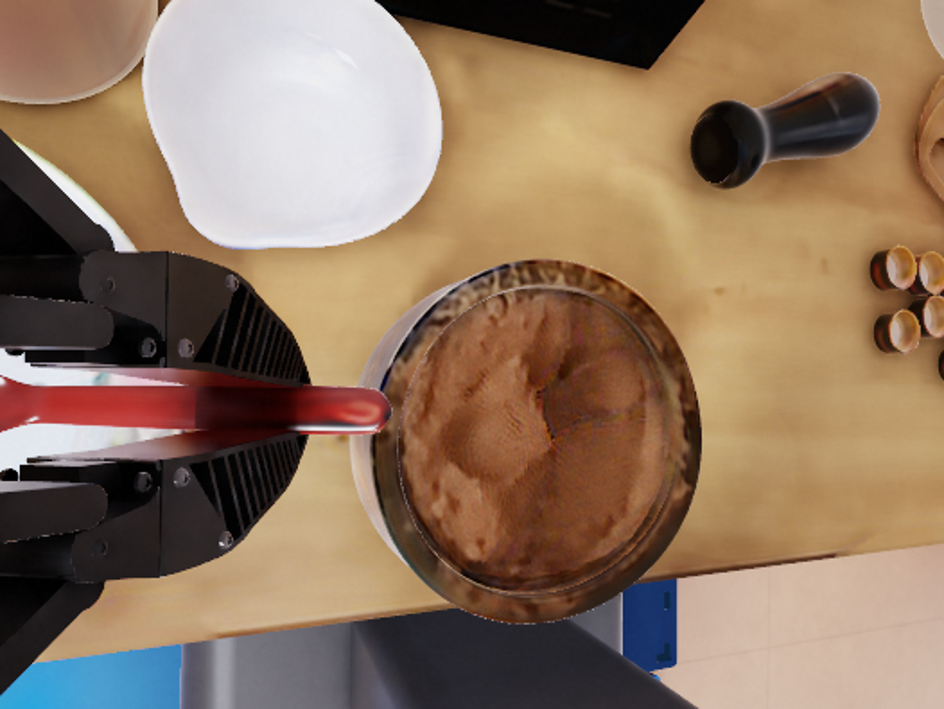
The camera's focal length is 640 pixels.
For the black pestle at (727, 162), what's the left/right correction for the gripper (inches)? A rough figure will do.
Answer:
right by 6 in
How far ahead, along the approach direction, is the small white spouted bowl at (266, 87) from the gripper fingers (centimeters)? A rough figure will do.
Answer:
10 cm
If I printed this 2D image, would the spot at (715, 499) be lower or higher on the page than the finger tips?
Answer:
lower
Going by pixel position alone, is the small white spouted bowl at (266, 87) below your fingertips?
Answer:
no
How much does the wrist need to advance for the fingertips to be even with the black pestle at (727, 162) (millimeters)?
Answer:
192 mm
